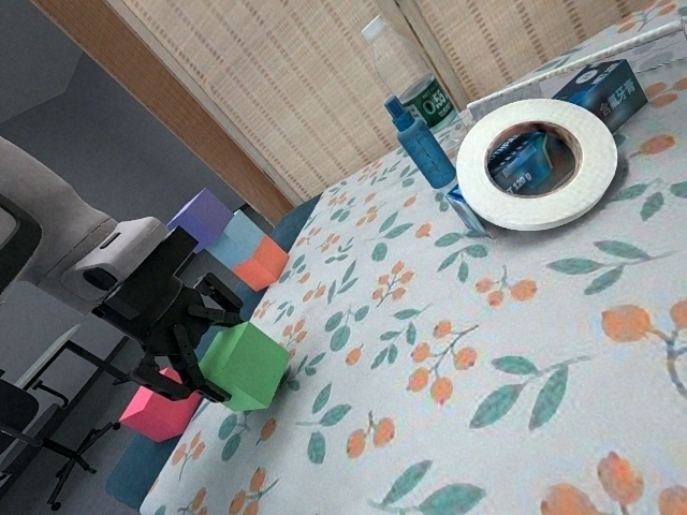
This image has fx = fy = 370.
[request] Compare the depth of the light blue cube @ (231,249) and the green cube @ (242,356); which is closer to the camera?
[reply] green cube
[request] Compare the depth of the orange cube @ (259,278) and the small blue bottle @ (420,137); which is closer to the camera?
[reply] small blue bottle
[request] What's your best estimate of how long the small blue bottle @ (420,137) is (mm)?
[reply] 115
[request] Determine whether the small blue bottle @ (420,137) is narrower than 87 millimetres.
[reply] yes
